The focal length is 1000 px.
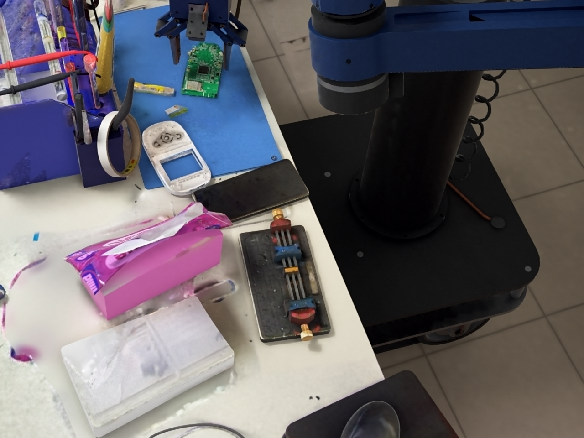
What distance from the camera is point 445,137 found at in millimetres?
1682

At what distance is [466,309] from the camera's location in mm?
1945

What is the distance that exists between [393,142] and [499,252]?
35.7cm

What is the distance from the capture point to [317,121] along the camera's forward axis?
2.063 metres

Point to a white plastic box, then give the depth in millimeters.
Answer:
[133,360], 1214 millimeters

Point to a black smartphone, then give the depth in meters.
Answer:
(244,194), 1.395 meters

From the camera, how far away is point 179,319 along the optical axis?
1249 millimetres

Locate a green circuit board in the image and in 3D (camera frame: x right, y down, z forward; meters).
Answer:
[200, 77], at (-0.138, -0.215, 1.515)

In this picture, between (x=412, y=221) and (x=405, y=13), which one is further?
(x=412, y=221)

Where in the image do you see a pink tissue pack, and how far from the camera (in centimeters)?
(161, 266), 125.0 centimeters

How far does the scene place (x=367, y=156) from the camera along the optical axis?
1.844 m

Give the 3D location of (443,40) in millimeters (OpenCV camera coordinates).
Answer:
(147, -173, 965)

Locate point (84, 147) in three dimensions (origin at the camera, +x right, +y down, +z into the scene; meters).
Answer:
(-0.275, -0.095, 1.320)

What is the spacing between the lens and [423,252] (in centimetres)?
189.7

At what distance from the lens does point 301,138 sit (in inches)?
80.12

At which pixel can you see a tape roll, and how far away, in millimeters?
(109, 169), 1328 millimeters

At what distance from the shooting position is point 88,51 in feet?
4.459

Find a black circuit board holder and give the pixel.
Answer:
(276, 287)

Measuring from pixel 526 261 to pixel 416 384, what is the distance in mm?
722

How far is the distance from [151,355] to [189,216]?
0.176 metres

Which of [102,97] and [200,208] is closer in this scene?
[200,208]

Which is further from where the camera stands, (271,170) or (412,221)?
(412,221)

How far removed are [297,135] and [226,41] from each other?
24.75 inches
